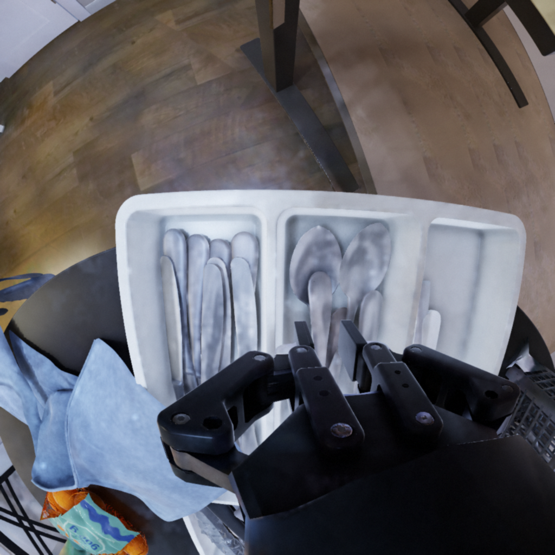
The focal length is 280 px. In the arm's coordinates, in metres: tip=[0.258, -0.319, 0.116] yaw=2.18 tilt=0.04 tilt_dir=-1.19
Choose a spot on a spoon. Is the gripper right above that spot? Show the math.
Spoon: at (319, 294)
Going straight down, the gripper lands at: (316, 318)
Gap right in the picture ~ 0.002 m
Gap up in the picture ~ 0.018 m
Picture right, in the arm's axes = (cos(yaw), sin(yaw)) = (cos(2.18), sin(2.18)) = (-0.572, 0.820)
Picture up, in the arm's axes = (-sin(yaw), cos(yaw)) = (-0.820, -0.572)
Move = gap right * picture right + gap up * picture up = 0.002 * (-0.572, 0.820) + 0.018 * (-0.820, -0.572) = (-0.016, -0.009) m
Target = tip + move = (0.258, -0.319) + (-0.016, -0.009) = (0.242, -0.328) m
Distance to move = sqrt((-0.016)**2 + (-0.009)**2) = 0.018 m
Lined up (within 0.02 m)? 0.018 < 0.02, so yes
